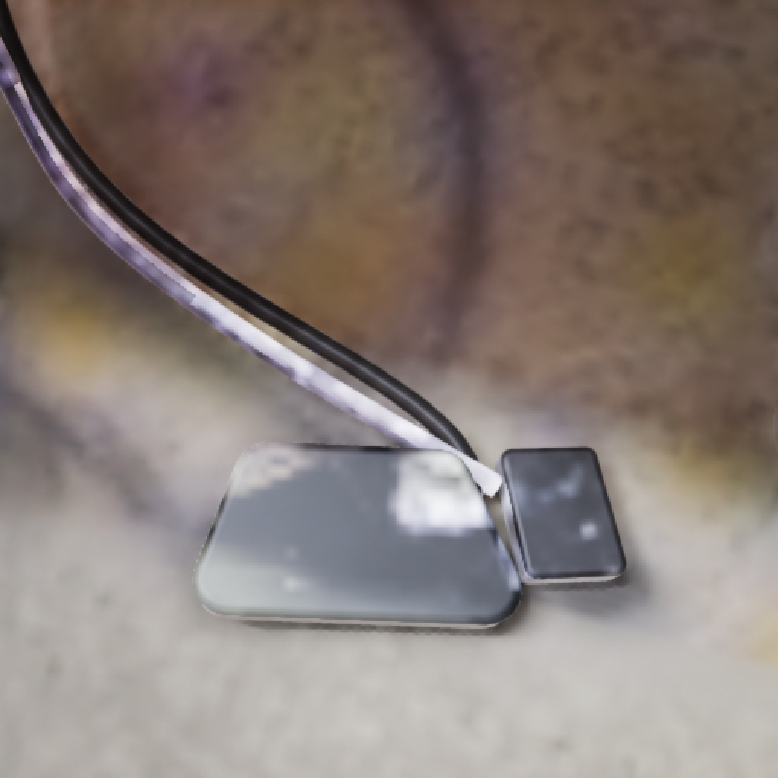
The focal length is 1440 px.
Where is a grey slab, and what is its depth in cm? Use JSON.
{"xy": [262, 541], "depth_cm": 49.0}
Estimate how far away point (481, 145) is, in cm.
53.9
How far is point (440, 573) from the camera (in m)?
0.488
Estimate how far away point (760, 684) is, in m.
0.506
